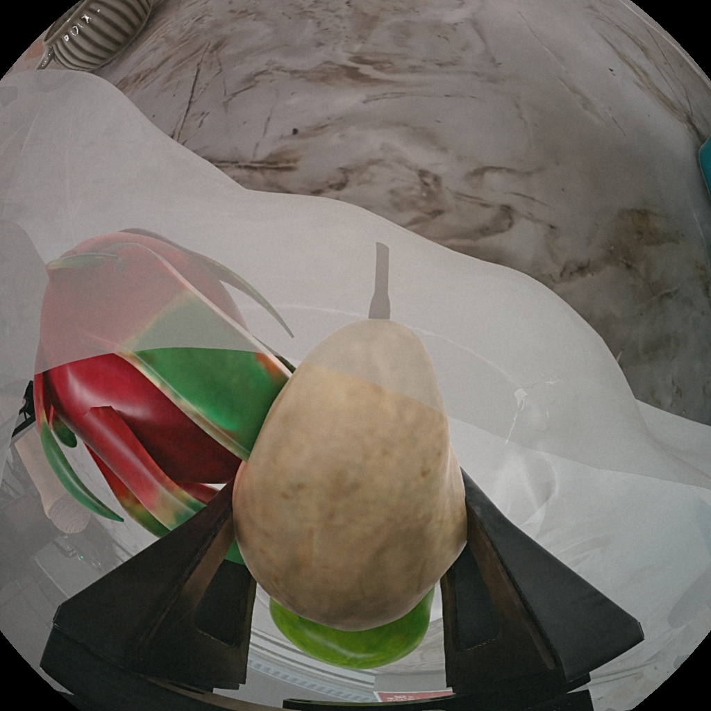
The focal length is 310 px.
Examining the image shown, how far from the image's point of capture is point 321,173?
0.121 metres

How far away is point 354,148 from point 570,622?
16.8 cm

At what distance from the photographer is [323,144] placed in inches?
4.67

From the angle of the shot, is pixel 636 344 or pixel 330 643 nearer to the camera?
pixel 330 643

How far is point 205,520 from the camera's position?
0.204 feet

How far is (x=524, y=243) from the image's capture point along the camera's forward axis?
113 millimetres

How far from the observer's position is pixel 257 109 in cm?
11.9

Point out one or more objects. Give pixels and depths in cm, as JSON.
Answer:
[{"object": "cream coloured fruit", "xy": [331, 486], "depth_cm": 5.4}]

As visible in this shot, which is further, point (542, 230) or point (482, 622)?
point (542, 230)

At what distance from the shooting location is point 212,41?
0.369ft

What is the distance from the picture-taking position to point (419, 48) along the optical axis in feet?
0.331

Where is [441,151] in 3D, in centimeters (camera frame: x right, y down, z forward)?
(3.8, -8.9, 11.2)

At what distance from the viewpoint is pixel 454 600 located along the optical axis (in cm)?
7.0

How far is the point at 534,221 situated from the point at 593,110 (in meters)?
0.087

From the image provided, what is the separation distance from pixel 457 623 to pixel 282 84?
23.7 cm

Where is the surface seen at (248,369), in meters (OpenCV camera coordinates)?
(-0.026, 0.003, 0.072)

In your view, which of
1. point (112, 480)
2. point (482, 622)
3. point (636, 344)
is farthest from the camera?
point (636, 344)

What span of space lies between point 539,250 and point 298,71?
0.151m
